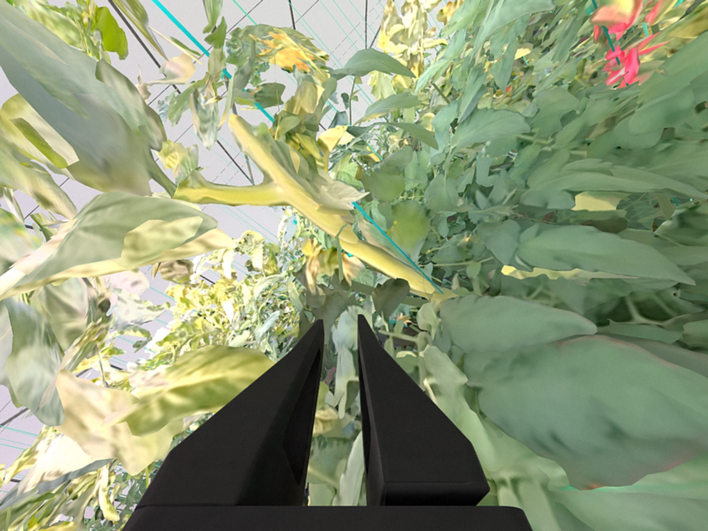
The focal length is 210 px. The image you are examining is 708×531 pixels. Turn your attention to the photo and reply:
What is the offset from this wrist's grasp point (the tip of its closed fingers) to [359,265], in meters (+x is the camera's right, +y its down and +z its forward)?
(0.013, -0.034, 0.087)

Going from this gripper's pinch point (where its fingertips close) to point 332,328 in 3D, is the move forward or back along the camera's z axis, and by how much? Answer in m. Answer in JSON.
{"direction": "forward", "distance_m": 0.168}

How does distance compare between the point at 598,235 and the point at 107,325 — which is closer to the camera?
the point at 107,325

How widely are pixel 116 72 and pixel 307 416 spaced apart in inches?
6.23

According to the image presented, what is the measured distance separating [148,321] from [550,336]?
0.976 feet

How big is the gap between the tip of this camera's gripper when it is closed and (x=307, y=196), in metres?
0.090

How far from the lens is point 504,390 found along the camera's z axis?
0.413ft

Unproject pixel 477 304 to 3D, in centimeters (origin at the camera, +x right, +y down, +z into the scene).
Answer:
(8.1, 2.6, 13.7)

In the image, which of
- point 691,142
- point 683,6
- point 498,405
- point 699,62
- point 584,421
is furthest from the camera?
point 683,6

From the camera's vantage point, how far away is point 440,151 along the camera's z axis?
1.018ft

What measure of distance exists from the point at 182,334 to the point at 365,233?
761 millimetres

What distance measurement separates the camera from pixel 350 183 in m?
0.556

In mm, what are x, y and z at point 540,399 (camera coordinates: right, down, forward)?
(98, 70, 110)

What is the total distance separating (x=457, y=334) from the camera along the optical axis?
14.1 centimetres

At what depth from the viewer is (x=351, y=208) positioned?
14.6 centimetres

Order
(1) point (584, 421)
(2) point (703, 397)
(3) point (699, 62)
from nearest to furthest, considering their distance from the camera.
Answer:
1. (2) point (703, 397)
2. (1) point (584, 421)
3. (3) point (699, 62)

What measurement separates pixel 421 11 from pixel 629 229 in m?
0.997

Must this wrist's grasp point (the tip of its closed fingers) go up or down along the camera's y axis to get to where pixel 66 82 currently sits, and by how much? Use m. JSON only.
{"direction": "up", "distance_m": 0.092}

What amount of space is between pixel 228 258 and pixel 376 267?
440mm

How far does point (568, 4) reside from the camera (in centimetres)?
29.1

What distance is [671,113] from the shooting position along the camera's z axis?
0.176 m

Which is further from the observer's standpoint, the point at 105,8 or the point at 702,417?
the point at 105,8

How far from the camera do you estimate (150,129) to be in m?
0.104

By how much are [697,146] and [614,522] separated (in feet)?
1.087

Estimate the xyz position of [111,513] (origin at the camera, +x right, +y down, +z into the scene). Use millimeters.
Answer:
(-549, 560, 472)

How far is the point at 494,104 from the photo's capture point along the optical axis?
71.9 cm

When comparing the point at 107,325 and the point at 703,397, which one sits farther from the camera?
the point at 107,325
